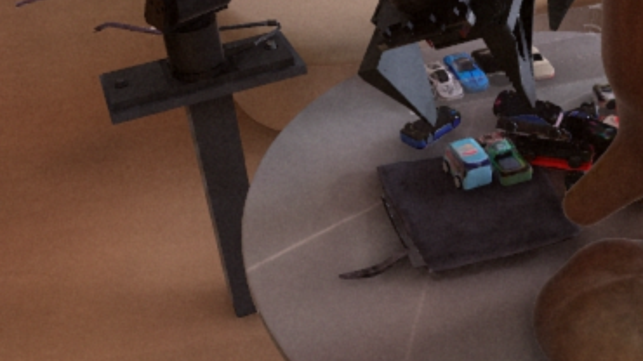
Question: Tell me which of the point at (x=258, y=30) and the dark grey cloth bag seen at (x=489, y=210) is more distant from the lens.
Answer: point at (x=258, y=30)

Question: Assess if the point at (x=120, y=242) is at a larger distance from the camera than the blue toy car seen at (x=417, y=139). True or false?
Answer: true

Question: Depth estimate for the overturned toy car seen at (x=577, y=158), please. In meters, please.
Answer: 0.65

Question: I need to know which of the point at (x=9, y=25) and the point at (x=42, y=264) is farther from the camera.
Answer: point at (x=9, y=25)

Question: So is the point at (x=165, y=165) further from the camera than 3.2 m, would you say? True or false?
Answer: false

